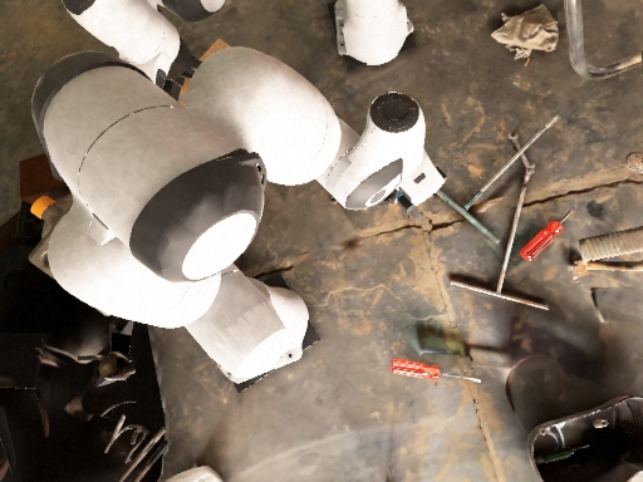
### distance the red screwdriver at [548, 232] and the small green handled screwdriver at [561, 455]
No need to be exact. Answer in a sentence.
The estimated distance from the small green handled screwdriver at [561, 455] to the red screwdriver at [548, 232] is 0.41 m.

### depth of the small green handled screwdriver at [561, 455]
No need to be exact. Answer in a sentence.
The picture puts the small green handled screwdriver at [561, 455] at a depth of 0.82 m.

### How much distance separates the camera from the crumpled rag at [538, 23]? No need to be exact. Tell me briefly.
The crumpled rag at [538, 23] sits 1.04 m from the camera.

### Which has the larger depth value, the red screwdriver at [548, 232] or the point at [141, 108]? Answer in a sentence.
Of the red screwdriver at [548, 232] and the point at [141, 108], the one sitting further away is the red screwdriver at [548, 232].

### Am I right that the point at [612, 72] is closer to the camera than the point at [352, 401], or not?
Yes

